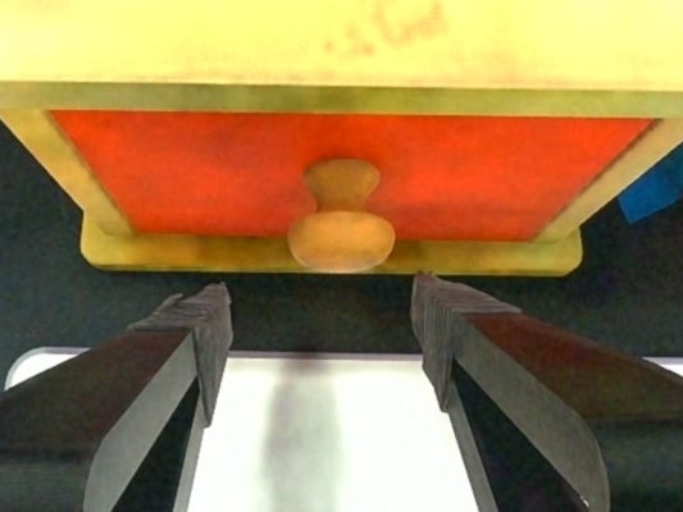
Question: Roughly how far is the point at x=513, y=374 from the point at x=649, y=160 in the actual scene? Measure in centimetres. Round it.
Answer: Roughly 7 centimeters.

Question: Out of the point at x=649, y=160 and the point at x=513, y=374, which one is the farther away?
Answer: The point at x=649, y=160.

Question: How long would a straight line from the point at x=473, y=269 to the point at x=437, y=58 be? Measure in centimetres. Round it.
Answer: Roughly 11 centimeters.

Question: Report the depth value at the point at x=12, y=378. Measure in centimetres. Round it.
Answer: Roughly 18 centimeters.

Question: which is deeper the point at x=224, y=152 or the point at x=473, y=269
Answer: The point at x=473, y=269.

